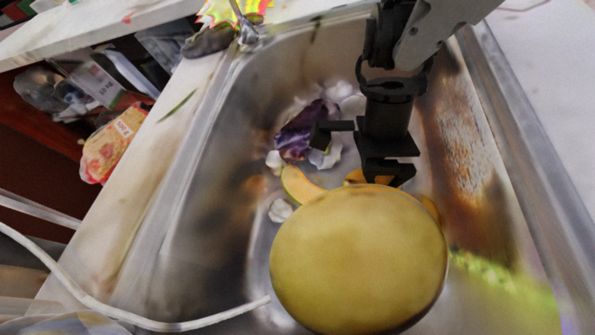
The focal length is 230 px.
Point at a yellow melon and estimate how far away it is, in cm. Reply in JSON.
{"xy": [378, 267], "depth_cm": 21.5}
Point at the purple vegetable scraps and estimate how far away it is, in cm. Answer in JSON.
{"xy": [290, 141], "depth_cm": 46.1}
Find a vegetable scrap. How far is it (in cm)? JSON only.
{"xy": [272, 158], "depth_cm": 44.7}
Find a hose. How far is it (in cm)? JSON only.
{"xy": [87, 300], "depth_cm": 20.2}
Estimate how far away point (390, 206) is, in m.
0.247
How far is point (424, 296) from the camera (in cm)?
21.9
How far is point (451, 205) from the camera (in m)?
0.288
